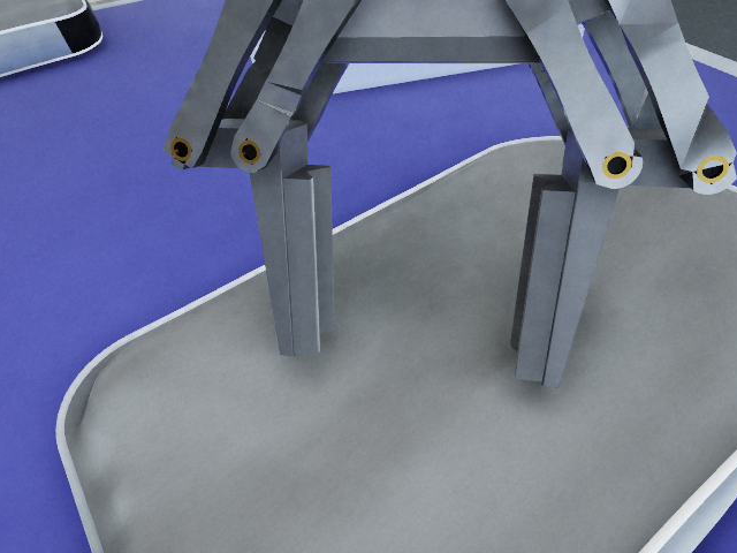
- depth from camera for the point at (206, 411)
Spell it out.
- six inches
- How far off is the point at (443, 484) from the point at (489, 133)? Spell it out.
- nine inches
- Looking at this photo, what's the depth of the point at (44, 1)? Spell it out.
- eighteen inches
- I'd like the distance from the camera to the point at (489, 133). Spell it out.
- twelve inches
